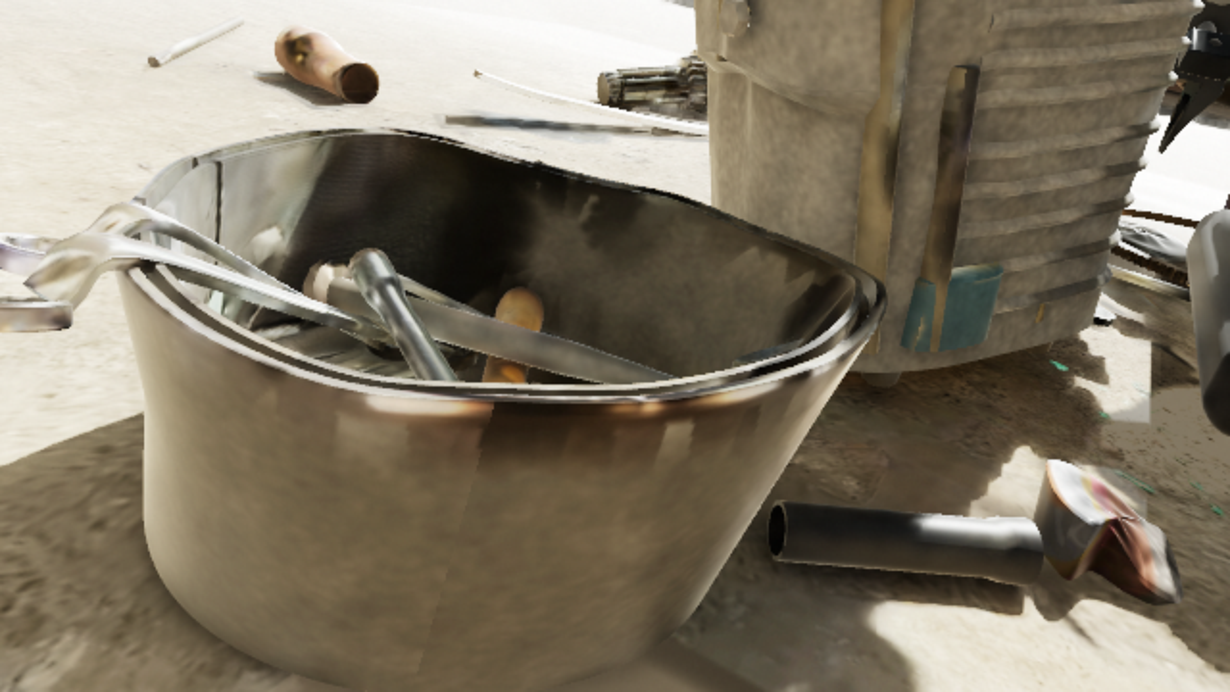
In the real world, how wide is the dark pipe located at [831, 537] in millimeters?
30
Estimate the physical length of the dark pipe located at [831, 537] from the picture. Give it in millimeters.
141
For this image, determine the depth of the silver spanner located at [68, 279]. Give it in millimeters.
285
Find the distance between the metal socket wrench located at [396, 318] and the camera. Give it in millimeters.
444
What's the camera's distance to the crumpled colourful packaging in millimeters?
463
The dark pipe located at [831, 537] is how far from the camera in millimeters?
431
